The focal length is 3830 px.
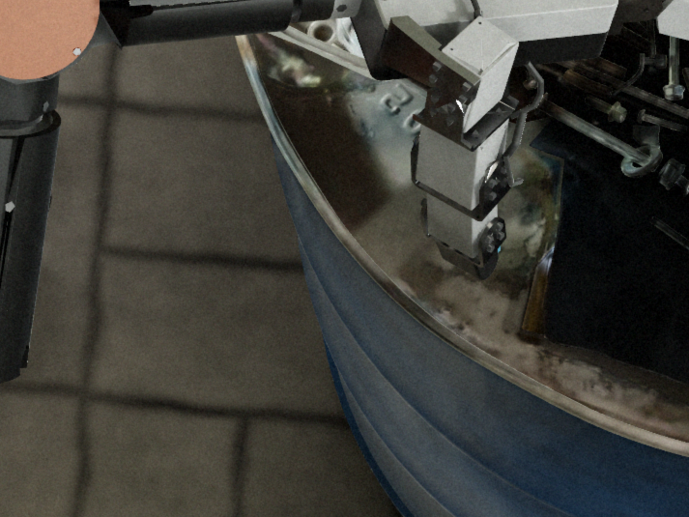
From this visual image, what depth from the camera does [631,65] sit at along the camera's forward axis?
6.328ft

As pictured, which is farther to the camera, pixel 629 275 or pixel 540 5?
pixel 629 275

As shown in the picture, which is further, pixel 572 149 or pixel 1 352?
pixel 572 149

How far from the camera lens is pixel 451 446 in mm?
2253

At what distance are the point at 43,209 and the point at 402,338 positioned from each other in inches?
12.96

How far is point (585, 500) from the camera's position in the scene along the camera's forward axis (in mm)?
2146

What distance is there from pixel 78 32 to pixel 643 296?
13.68 inches

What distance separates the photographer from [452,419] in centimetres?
215.5

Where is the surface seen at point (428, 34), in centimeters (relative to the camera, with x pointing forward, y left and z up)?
(170.0, -3.7, 10.0)

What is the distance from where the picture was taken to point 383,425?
2464 mm

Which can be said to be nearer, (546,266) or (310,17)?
(310,17)

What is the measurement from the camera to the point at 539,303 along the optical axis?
6.240 feet

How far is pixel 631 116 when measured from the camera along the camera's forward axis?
192.1cm

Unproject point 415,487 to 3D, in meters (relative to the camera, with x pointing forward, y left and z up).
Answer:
(2.585, -0.048, -0.154)

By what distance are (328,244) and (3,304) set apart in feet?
1.119

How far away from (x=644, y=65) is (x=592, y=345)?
145mm

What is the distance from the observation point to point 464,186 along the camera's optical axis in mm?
1745
